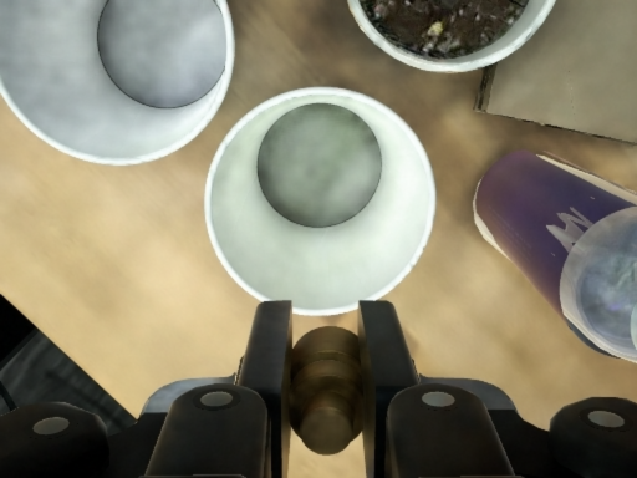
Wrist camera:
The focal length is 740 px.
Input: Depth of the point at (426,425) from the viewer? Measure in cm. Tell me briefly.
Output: Close to 8.4 centimeters.
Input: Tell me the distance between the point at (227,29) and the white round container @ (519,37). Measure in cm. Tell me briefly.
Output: roughly 10.8 centimeters
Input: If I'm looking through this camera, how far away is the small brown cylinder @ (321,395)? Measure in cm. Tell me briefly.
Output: About 11.7 centimeters.
